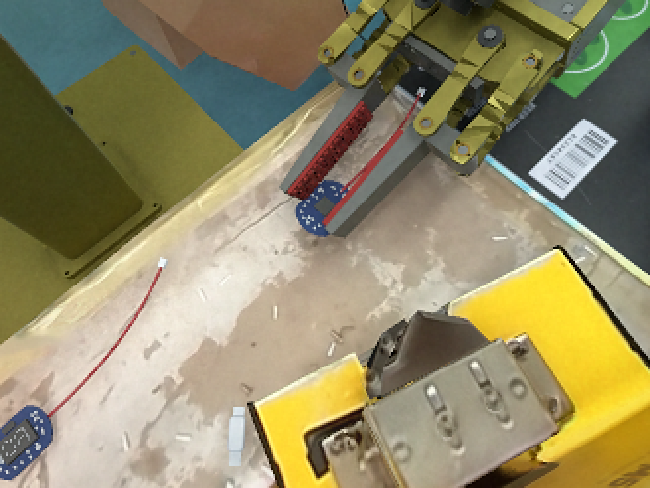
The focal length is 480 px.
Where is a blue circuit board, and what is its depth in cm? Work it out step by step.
Location: (38, 433)
Endpoints: (2, 425), (35, 459)
Apparent span = √((35 − 2)² + (459 − 425)²) = 47 px
Actual span ≈ 2.3 cm
Depth = focal length × actual span ÷ apparent span = 480 × 2.3 ÷ 47 = 23.5 cm
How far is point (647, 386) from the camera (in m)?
0.149
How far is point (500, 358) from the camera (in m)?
0.134
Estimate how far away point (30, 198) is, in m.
0.589
